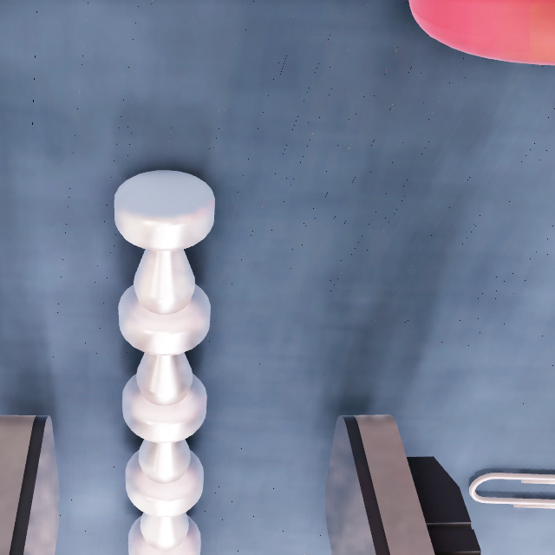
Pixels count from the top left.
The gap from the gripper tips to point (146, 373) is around 0.02 m.
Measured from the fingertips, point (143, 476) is 0.01 m away.
